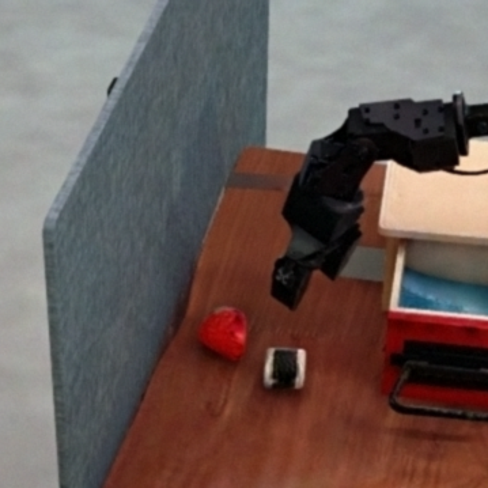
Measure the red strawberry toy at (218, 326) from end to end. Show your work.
Real size ≈ 4.1 cm
Endpoints: (203, 319), (244, 339)
Size in pixels = √((244 - 203)² + (339 - 319)²) = 46 px
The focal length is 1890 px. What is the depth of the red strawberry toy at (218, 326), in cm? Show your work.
Depth = focal length × real size / size in pixels = 1890 × 4.1 / 46 = 168.5 cm
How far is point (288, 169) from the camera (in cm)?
193.3
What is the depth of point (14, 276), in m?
2.91
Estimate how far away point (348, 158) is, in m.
1.48
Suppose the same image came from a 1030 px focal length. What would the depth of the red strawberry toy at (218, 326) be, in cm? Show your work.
Depth = focal length × real size / size in pixels = 1030 × 4.1 / 46 = 91.8 cm
